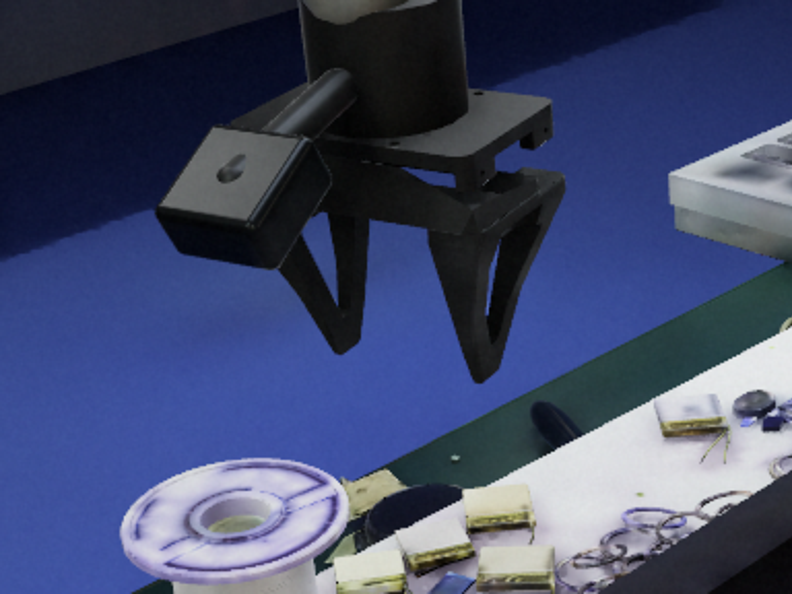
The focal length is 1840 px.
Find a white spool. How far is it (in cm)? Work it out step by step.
Position in the image: (213, 518)
Edge pixels: (122, 525), (345, 525)
Span in pixels = 345 - 122 = 223 px
Physical span ~ 6.3 cm
Depth = focal length * physical span / span in pixels = 1840 * 6.3 / 223 = 52.0 cm
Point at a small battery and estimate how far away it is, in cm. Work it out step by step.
Position in the image: (500, 504)
Edge pixels: (466, 519), (533, 512)
Span in pixels = sqrt((533 - 466)**2 + (519 - 512)**2) = 67 px
Physical span ~ 2.3 cm
Depth = focal length * physical span / span in pixels = 1840 * 2.3 / 67 = 63.2 cm
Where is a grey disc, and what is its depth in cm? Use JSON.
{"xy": [766, 409], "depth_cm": 66.8}
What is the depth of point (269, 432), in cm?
241.8
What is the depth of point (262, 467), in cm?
53.5
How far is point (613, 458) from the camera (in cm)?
64.9
